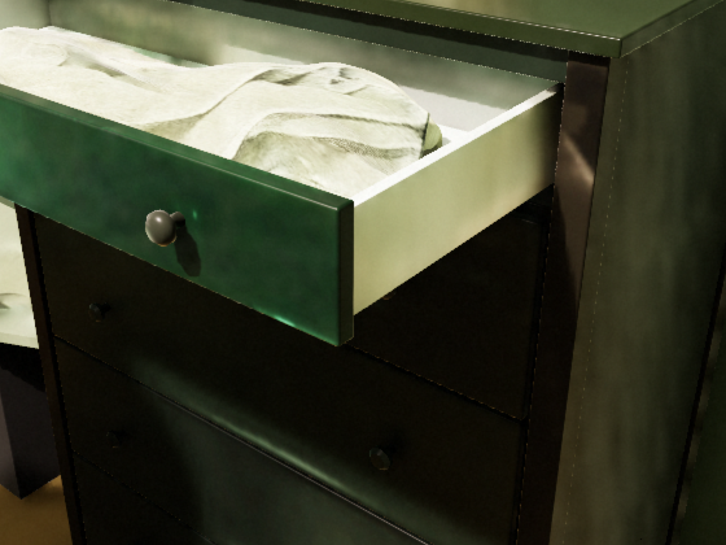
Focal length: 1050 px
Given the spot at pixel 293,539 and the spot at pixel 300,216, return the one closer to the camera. spot at pixel 300,216
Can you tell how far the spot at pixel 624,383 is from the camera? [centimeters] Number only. 110.4
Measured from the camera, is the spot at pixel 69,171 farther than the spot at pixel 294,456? no
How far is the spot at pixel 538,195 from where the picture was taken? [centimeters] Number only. 93.6
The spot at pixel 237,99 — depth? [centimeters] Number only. 89.4
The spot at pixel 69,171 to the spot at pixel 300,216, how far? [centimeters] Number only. 25.1
